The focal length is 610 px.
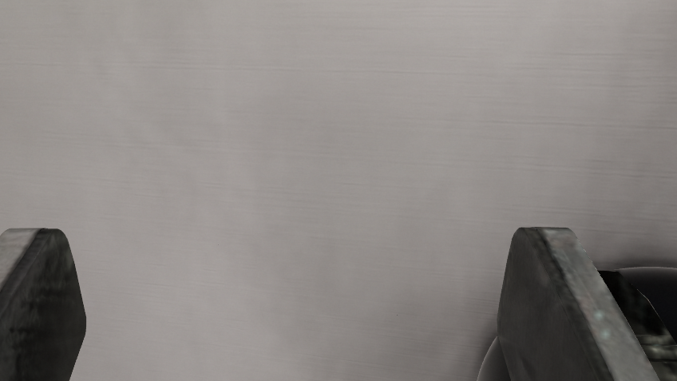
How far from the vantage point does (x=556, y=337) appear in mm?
70

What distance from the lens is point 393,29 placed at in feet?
1.284

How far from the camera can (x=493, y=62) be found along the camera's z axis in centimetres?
38.7

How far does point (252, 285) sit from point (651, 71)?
334mm

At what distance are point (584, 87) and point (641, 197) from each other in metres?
0.086

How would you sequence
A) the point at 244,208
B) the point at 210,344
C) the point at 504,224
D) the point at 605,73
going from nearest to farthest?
the point at 605,73
the point at 504,224
the point at 244,208
the point at 210,344

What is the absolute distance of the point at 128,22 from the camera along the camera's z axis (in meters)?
0.431

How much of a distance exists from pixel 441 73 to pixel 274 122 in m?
0.125

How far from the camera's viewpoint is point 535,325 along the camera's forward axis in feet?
0.252

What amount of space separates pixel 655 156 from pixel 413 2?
18.1cm

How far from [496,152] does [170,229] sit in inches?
10.65

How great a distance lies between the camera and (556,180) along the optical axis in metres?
0.413

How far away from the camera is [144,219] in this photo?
0.508 m

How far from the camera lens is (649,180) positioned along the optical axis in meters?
0.398

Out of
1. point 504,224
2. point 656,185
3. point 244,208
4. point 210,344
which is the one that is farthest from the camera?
point 210,344

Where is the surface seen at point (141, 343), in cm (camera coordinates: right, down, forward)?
(-18.7, 14.5, 57.7)

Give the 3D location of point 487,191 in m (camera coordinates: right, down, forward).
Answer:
(0.104, 0.001, 0.427)

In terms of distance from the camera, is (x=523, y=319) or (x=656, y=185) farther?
(x=656, y=185)

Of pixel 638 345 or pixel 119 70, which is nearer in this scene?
pixel 638 345

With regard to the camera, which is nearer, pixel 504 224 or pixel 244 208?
pixel 504 224

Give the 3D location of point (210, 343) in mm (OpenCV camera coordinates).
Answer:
(-117, 140, 556)

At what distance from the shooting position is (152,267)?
0.531 metres

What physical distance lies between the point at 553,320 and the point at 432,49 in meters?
0.339
